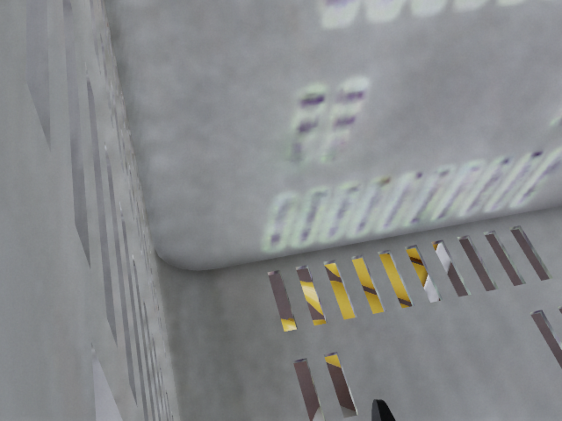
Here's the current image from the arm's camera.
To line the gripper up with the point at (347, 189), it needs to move 2.9 inches right.
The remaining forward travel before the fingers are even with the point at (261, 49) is 9.1 inches.
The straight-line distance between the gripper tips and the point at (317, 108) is 10.4 inches.
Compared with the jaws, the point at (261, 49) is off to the right.
